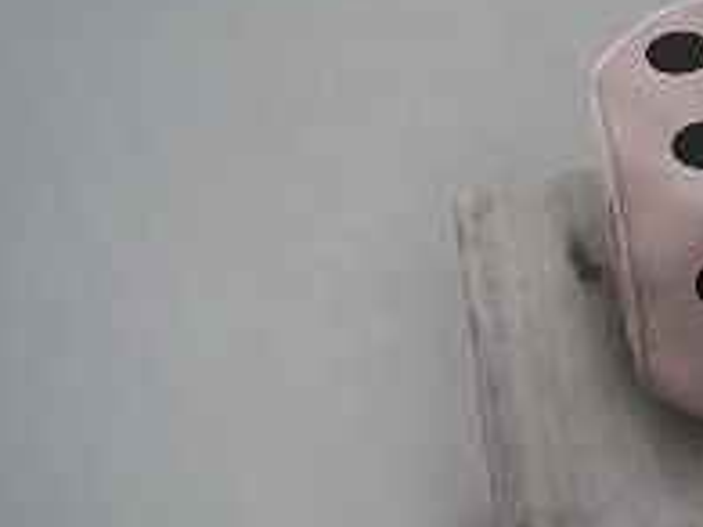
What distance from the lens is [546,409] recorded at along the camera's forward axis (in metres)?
0.136

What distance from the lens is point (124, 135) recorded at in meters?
0.254

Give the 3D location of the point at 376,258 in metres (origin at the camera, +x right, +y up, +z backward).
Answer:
(0.004, 0.001, -0.224)

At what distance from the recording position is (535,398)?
0.137 metres

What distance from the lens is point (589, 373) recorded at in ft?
0.452

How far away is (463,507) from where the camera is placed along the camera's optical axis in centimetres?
19.1

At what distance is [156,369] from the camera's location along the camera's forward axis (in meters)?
0.217

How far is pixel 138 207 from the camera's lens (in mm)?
242

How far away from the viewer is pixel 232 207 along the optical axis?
0.779ft

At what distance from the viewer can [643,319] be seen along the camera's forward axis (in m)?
0.120
